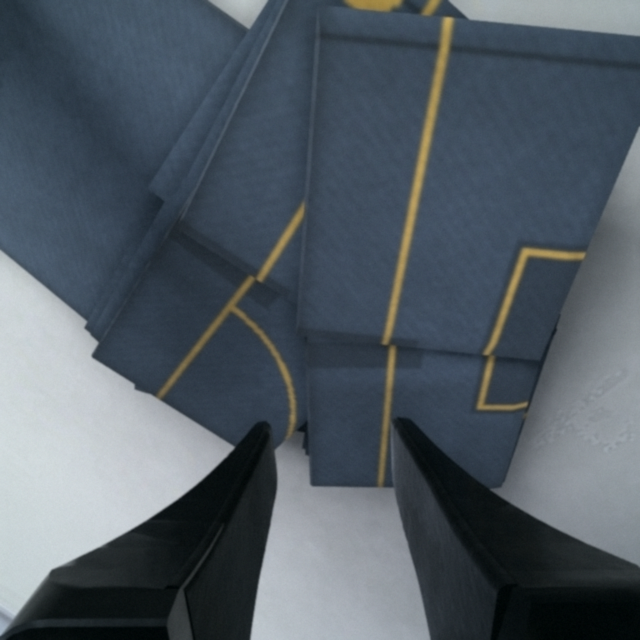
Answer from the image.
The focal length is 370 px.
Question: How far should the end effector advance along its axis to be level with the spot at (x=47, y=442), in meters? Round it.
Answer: Looks like 0.08 m.

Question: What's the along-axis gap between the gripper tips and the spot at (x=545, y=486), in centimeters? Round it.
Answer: 5 cm along the approach axis.

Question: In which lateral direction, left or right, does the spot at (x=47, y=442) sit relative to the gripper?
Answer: Hmm, left.

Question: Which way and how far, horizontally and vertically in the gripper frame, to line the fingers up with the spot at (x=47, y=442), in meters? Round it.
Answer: Shift 0.16 m left and 0.06 m down.

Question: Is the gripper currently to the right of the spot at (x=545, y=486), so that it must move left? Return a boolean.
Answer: False

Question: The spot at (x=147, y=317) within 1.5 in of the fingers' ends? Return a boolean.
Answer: False

